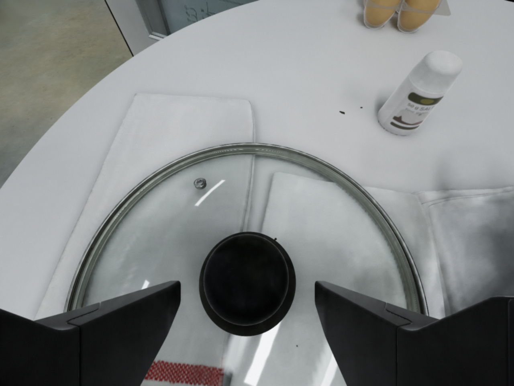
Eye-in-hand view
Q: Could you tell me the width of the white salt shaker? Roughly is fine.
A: 4 centimeters
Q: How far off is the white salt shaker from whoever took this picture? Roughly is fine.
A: 21 centimeters
